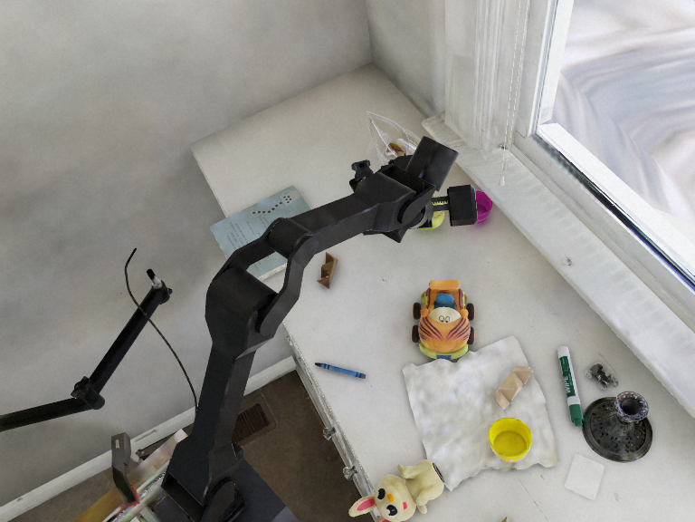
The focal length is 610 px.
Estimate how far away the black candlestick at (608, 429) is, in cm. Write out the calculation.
Actual size ≈ 9.5 cm
Opposite edges: (582, 434), (650, 423)
Apparent size = √((650 - 582)² + (434 - 423)²) = 69 px
Distance = focal length · actual size / apparent size = 610 · 9.5 / 69 = 84.0 cm
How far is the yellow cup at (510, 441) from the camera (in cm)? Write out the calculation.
Actual size ≈ 6.0 cm
Opposite edges: (510, 418), (510, 461)
Apparent size = 461 - 418 = 43 px
Distance = focal length · actual size / apparent size = 610 · 6.0 / 43 = 85.1 cm
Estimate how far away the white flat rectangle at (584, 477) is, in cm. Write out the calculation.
Actual size ≈ 5.0 cm
Opposite edges: (579, 493), (590, 459)
Apparent size = √((590 - 579)² + (493 - 459)²) = 36 px
Distance = focal length · actual size / apparent size = 610 · 5.0 / 36 = 84.7 cm
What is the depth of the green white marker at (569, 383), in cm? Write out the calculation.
Actual size ≈ 9.1 cm
Opposite edges: (562, 346), (574, 404)
Apparent size = √((574 - 562)² + (404 - 346)²) = 59 px
Distance = focal length · actual size / apparent size = 610 · 9.1 / 59 = 94.1 cm
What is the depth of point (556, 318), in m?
0.983
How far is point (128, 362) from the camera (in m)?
1.749
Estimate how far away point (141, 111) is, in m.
1.221
